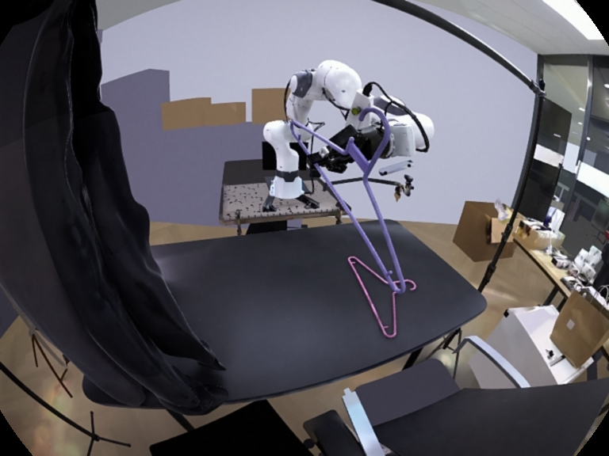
Quick one: the black hanging rod @ (425, 17) or the spot at pixel (270, 275), which is farther out from the camera? Reply in plain English. Answer: My answer is the spot at pixel (270, 275).
Depth-wise, the spot at pixel (263, 370) or the spot at pixel (120, 209): which comes first? Reply in plain English. Answer: The spot at pixel (120, 209), it seems.
Calculate the distance from the purple hanger @ (365, 169) to the black hanging rod @ (425, 17). Reply in plain English. Answer: Approximately 0.299m.
